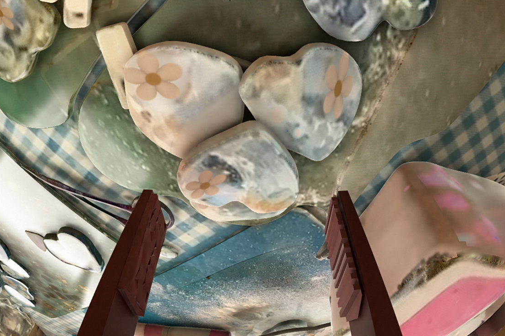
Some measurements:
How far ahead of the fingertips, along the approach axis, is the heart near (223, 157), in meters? 0.008 m more.
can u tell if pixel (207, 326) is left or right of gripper Left, as far as I can tell.
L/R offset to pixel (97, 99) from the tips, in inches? For pixel (97, 99): 2.7 in to the left.
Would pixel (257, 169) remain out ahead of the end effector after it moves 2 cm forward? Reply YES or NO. NO
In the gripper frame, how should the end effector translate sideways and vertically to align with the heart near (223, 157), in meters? You'd move 0.008 m to the left and 0.021 m up.
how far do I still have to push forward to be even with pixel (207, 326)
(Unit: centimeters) Looks like 3.5 cm.
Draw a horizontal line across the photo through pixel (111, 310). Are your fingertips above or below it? In the photo, the fingertips are above pixel (111, 310).
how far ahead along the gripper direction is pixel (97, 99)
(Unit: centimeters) Roughly 3.1 cm.
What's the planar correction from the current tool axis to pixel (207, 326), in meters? In the gripper's frame, pointing the fingers straight at pixel (207, 326) calls for a shift of 0.046 m to the left and 0.211 m down.
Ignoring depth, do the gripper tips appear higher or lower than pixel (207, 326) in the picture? The gripper tips are higher in the picture.
